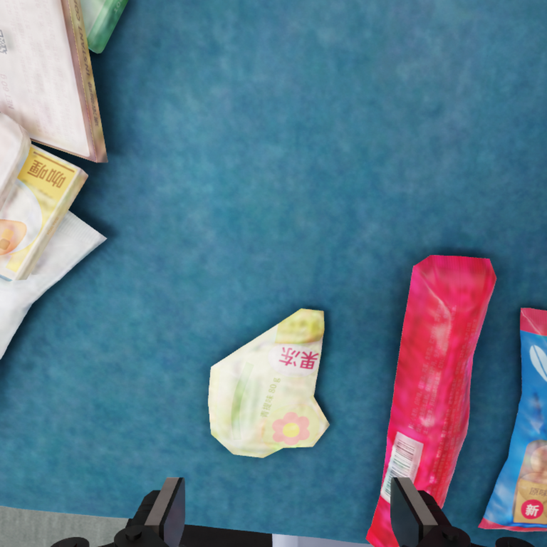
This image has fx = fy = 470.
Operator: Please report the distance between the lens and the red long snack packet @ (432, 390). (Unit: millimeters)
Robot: Approx. 312 mm
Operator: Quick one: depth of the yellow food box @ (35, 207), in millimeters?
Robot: Approx. 274 mm
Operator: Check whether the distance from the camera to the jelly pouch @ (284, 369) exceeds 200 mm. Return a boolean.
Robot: True
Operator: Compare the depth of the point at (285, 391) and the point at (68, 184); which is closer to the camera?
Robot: The point at (68, 184)
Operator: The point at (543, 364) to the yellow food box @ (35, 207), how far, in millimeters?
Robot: Approx. 354 mm
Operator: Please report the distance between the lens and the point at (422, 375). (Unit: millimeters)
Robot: Approx. 314 mm
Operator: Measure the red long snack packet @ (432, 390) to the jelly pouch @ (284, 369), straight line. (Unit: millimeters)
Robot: Approx. 101 mm
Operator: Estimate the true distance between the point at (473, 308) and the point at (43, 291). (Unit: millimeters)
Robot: Approx. 282 mm
